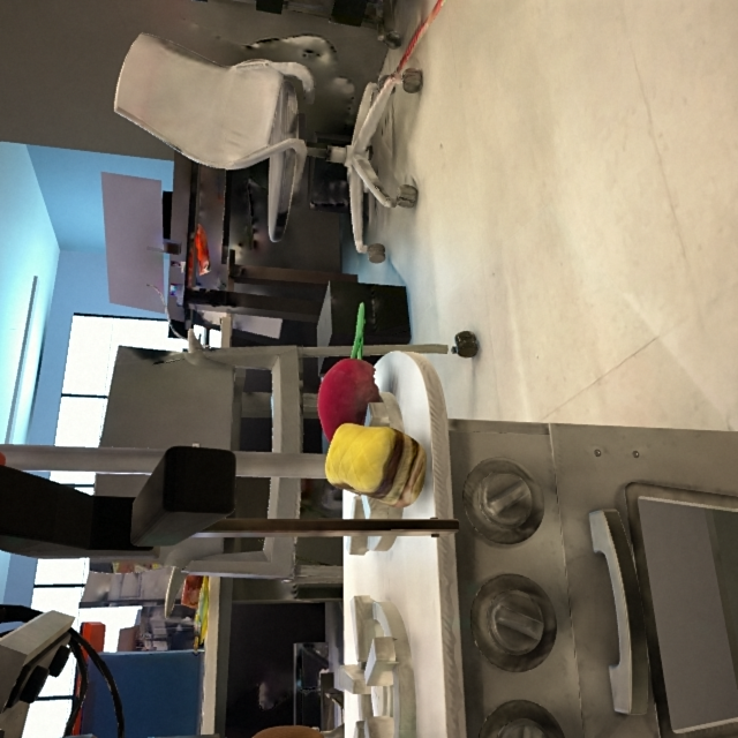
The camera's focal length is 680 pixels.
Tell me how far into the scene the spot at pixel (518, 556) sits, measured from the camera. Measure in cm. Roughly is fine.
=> 45 cm.
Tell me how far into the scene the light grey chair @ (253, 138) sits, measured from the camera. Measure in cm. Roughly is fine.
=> 210 cm.
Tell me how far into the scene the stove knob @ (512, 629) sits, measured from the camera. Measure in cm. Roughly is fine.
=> 43 cm.
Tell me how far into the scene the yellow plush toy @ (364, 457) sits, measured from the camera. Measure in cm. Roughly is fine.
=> 45 cm.
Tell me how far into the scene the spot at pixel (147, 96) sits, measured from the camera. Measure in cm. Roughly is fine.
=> 199 cm.
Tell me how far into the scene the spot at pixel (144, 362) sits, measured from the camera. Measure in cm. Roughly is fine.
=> 145 cm.
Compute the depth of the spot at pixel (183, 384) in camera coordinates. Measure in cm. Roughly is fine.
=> 146 cm.
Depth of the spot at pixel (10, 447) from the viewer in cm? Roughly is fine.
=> 64 cm.
